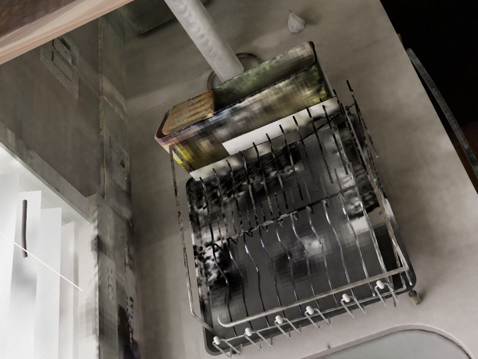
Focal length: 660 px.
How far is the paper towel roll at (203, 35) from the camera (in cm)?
136.6
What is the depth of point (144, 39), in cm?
172.6
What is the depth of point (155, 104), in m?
1.561
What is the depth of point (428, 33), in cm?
182.6
